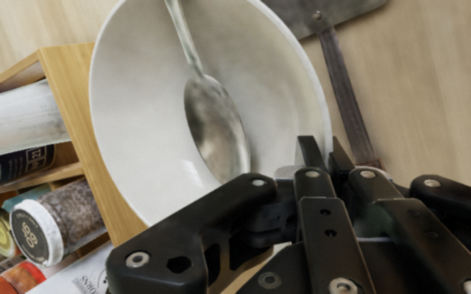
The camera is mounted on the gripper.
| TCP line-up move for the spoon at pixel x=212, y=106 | Left 1.9 inches; up 0.4 inches |
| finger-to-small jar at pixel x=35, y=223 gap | 8.6 inches |
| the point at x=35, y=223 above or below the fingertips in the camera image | Below |
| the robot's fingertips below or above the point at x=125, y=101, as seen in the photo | Below |
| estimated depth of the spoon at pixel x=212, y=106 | 8.1 inches |
